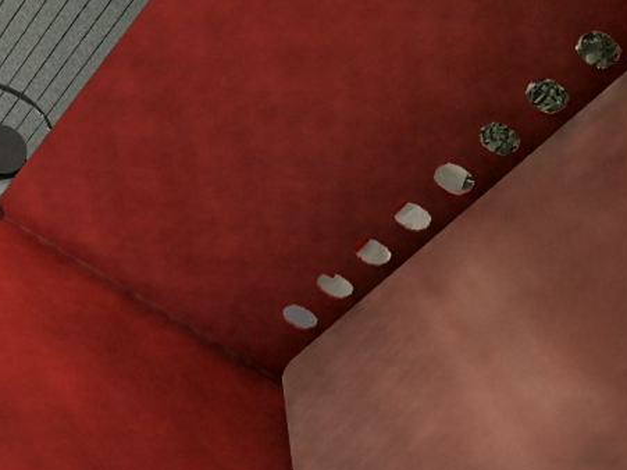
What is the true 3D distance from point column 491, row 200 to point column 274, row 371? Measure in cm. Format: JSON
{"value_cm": 12.5}

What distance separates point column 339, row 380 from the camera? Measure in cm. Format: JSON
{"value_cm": 25.9}

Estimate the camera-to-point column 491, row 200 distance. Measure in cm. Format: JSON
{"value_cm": 25.9}

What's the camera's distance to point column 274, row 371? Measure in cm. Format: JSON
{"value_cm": 32.8}

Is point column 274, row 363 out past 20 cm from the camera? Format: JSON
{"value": true}

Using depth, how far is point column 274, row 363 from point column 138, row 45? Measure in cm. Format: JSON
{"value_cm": 14.5}

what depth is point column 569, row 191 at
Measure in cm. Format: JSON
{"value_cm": 22.8}

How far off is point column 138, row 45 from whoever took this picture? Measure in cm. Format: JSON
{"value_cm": 29.2}

